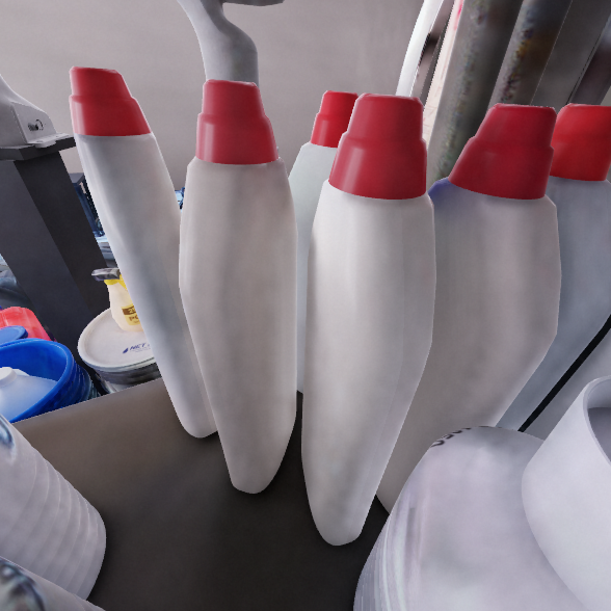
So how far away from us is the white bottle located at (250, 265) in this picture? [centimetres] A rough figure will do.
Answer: 12
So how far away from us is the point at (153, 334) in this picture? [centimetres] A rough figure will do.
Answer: 20
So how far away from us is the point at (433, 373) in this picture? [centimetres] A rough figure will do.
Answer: 14
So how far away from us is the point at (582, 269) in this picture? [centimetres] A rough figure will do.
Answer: 11
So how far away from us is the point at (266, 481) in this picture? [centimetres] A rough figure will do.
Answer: 24
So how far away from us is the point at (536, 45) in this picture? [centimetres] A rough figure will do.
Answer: 23
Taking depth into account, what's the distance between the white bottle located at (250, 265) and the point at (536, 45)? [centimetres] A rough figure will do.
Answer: 35
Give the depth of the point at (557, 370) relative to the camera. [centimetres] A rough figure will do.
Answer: 14
